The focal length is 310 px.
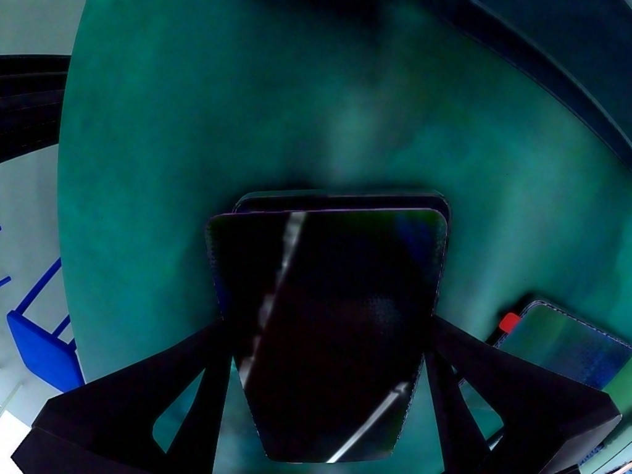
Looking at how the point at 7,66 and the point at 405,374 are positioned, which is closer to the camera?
the point at 405,374

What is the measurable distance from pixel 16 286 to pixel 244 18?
76.59 inches

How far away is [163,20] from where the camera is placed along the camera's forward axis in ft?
0.267

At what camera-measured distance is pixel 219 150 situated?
102mm

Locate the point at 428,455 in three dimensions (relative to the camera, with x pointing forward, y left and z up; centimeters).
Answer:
(19.2, -8.8, -17.2)

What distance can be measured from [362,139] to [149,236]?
0.093m

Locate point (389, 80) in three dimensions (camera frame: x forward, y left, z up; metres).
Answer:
(0.090, -0.024, 0.051)

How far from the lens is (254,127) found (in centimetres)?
9.9

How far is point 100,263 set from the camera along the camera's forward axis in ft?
0.409

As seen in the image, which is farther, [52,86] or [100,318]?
[52,86]

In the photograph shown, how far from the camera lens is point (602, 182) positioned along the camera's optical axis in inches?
3.88

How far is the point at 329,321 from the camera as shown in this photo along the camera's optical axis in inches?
4.18

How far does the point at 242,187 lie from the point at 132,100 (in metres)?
0.055

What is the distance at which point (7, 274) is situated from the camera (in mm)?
1099

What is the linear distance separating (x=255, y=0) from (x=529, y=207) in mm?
128

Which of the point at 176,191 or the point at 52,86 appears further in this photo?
the point at 52,86

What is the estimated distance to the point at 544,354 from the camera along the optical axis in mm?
129
